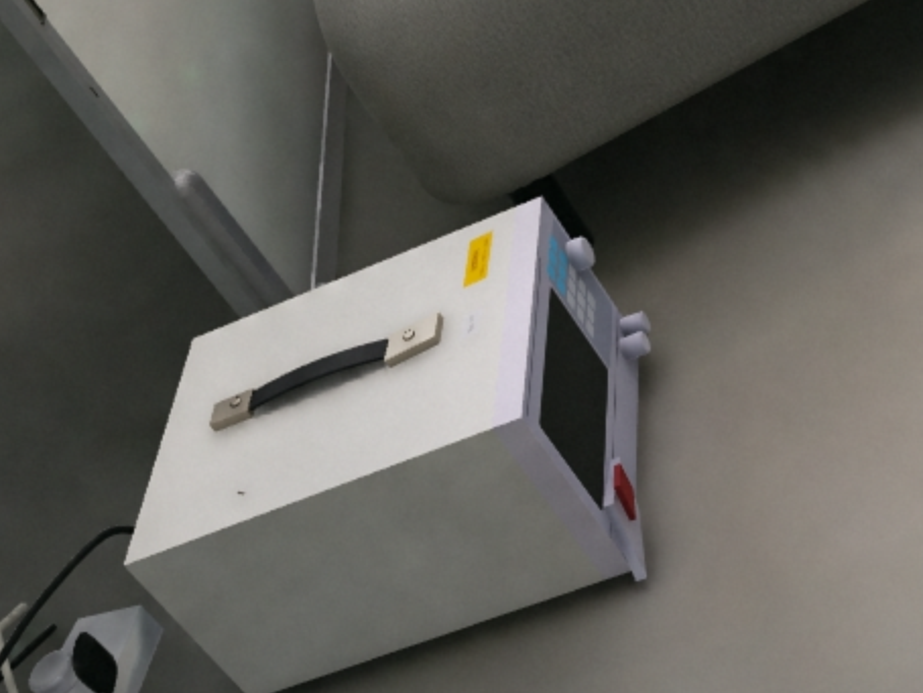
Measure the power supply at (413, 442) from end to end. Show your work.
Physical size ≈ 38.5 cm
Endpoints: (134, 529), (638, 373)
Apparent size = √((638 − 134)² + (529 − 373)²) = 528 px
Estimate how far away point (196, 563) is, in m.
1.35
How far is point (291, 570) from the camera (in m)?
1.36
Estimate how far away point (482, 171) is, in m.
1.56
